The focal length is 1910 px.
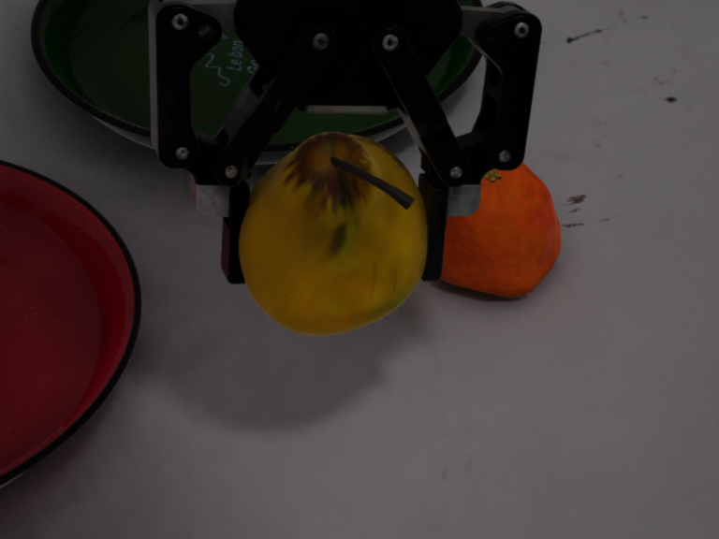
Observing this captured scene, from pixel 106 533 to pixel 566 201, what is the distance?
0.938 feet

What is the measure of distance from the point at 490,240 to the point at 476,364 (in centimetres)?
5.3

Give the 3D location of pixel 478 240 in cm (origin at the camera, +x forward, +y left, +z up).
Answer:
(80.3, -5.0, 1.2)

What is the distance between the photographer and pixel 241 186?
0.695 metres

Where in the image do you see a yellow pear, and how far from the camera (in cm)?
(333, 237), 67.1 cm

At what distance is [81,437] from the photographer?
754mm

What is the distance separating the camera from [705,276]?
2.750ft

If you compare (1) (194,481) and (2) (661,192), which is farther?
(2) (661,192)

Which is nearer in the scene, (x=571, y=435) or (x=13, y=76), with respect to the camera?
(x=571, y=435)

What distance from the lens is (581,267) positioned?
84.3cm

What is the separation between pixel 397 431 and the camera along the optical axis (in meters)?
0.758

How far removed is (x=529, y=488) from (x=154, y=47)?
0.725 feet

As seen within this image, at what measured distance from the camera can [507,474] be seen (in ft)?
2.424

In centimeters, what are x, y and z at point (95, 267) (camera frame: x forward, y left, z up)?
(81.5, 11.3, 0.1)

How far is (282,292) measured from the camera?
2.268 feet

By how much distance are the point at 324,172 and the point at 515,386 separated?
0.163m

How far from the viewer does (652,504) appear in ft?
2.384

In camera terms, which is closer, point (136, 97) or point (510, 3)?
point (510, 3)
